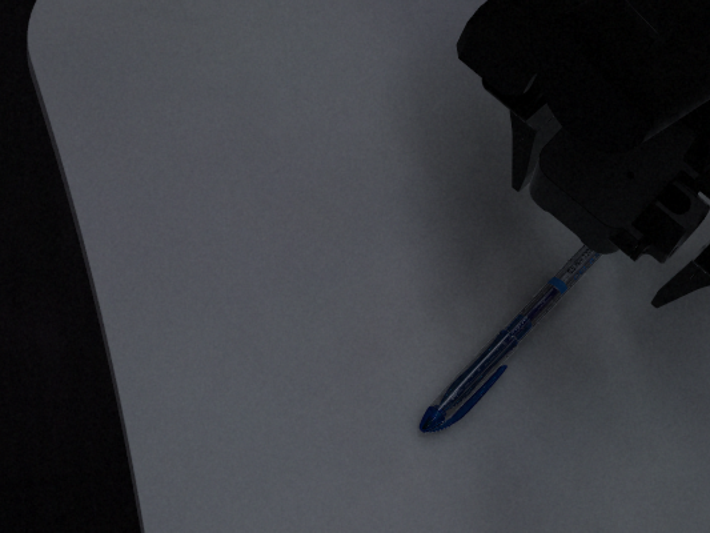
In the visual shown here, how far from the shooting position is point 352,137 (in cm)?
107.9

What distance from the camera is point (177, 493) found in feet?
3.265

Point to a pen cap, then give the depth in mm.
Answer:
(490, 355), 1028 mm

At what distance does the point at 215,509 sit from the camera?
99.5 centimetres

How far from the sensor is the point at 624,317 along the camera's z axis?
1059mm

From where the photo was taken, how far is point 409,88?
109.4 cm

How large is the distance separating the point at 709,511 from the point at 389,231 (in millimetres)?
200

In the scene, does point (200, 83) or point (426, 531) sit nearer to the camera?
point (426, 531)

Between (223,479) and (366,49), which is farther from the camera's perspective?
(366,49)

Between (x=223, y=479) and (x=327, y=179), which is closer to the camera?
(x=223, y=479)

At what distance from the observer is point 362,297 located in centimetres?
104.5

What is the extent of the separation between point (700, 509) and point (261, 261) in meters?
0.235

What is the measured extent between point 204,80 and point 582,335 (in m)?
0.222

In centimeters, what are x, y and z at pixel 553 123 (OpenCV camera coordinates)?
(9.0, -6.5, 100.3)

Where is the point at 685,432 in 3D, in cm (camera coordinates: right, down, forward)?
(15.5, 7.8, 103.9)

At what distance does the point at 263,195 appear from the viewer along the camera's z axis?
106.0cm

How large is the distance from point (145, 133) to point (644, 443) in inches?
11.01

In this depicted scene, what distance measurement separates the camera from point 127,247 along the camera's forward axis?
1040 mm
